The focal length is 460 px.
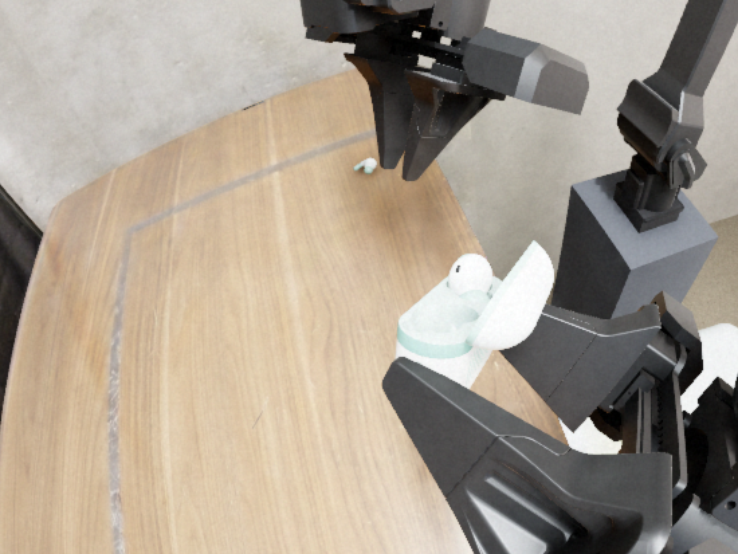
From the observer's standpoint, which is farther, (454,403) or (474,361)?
(474,361)

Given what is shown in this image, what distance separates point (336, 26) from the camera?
19.4 centimetres

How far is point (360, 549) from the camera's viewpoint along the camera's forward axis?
347 millimetres

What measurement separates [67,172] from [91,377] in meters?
0.518

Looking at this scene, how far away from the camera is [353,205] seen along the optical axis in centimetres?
58.4

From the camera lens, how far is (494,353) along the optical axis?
1.398 feet

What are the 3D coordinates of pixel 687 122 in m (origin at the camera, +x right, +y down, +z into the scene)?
(0.291, -0.149, 0.339)

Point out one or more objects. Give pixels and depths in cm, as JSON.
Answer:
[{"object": "white earbud case", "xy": [478, 327], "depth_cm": 10.8}]

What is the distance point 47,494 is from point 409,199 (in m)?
0.603

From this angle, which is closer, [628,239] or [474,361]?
[474,361]

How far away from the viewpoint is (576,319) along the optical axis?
161mm

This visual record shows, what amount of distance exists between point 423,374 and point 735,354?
1.077 m

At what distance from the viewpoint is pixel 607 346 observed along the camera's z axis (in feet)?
0.506

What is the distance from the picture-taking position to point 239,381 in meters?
0.472

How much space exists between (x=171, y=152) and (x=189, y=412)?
21.02 inches

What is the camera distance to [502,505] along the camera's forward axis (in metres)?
0.102

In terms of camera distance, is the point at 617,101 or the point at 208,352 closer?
the point at 208,352

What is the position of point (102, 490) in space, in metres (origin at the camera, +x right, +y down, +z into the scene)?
(-0.310, 0.239, 0.429)
